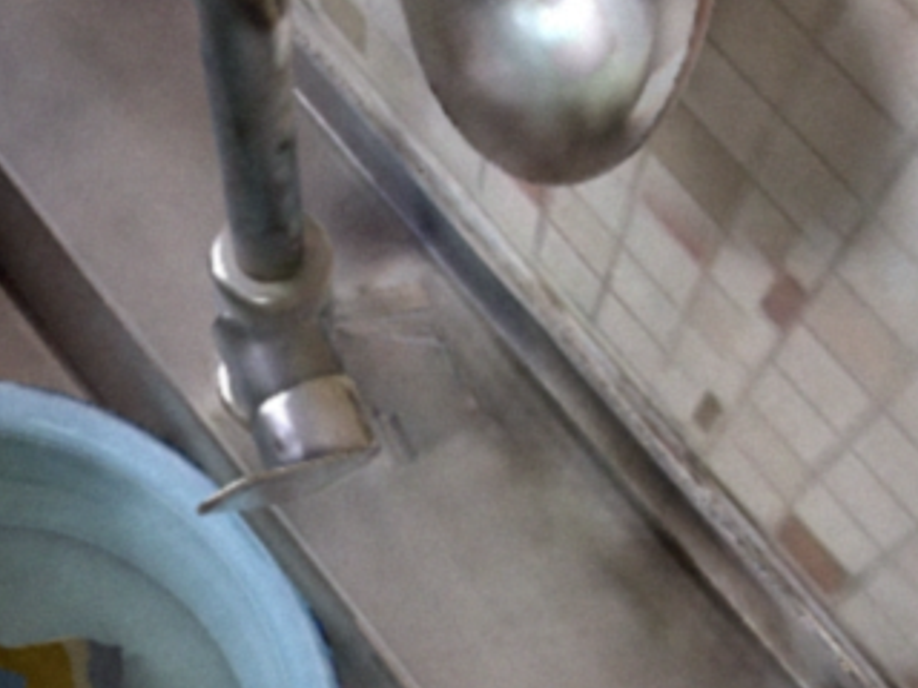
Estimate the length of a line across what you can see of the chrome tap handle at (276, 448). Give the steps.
Real span ≈ 3.3 cm
Edge pixels: (259, 407), (298, 498)
Span in the image = √((298 − 259)² + (498 − 407)²) = 99 px
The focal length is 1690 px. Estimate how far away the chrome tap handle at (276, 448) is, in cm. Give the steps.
Depth = focal length × real span / span in the image = 1690 × 3.3 / 99 = 56.3 cm
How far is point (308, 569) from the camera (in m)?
0.654
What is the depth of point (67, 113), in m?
0.709
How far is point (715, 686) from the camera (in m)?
0.642
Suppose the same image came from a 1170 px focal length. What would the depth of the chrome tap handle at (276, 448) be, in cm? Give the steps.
Depth = focal length × real span / span in the image = 1170 × 3.3 / 99 = 39.0 cm
